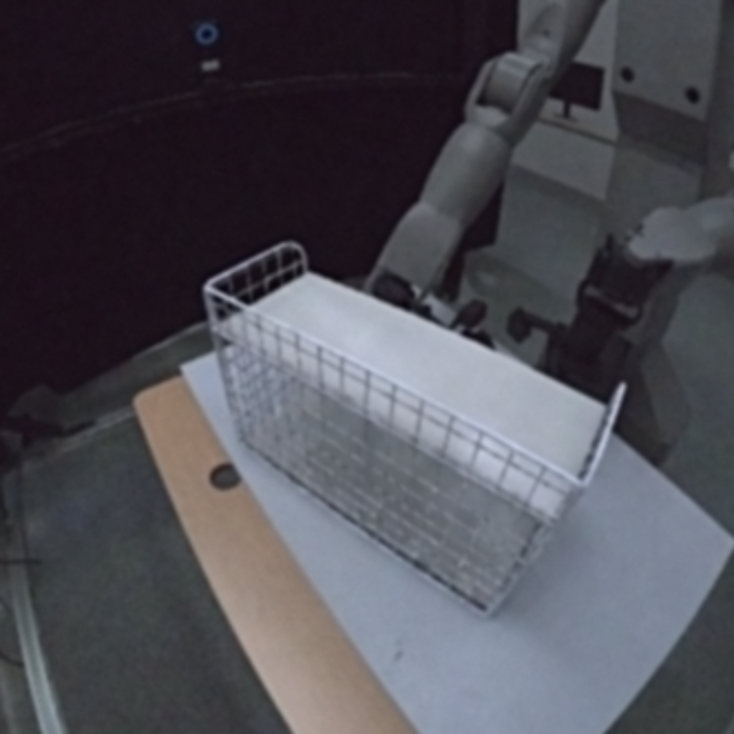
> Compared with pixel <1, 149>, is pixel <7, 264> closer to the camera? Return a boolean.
False
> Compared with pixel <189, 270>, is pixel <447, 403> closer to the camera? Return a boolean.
True
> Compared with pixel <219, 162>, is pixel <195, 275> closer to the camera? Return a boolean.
False
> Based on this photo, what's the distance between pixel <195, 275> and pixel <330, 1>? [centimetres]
~101.3 cm
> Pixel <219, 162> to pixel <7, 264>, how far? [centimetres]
~68.7 cm
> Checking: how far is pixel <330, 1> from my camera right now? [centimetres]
~107.0 cm
